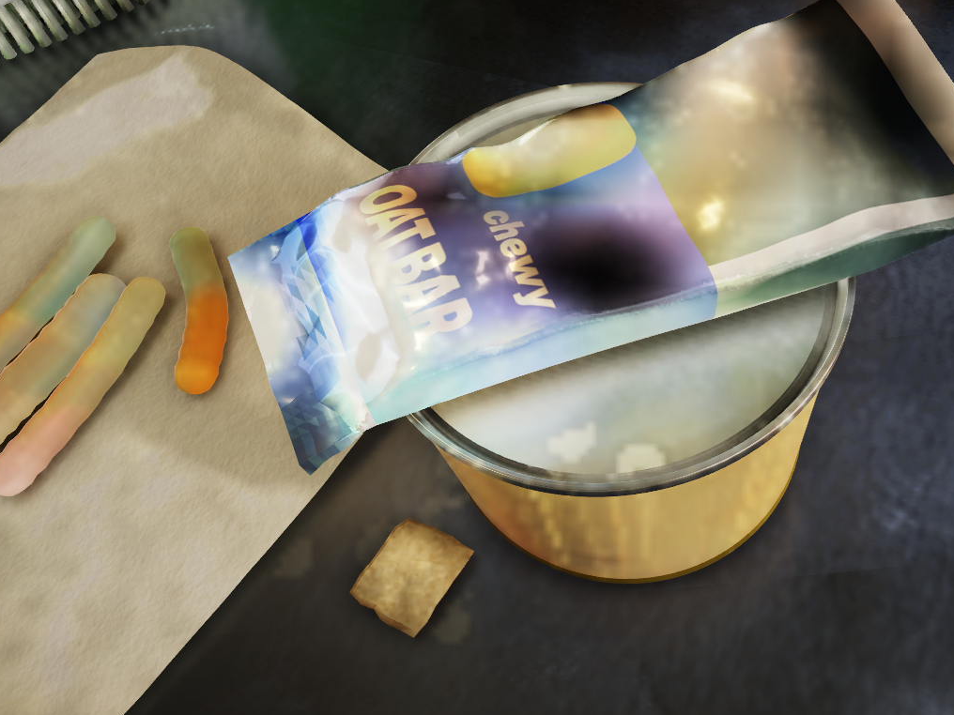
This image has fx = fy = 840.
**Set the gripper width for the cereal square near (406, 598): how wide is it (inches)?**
0.7 inches.

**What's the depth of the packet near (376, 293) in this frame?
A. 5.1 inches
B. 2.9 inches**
A. 5.1 inches

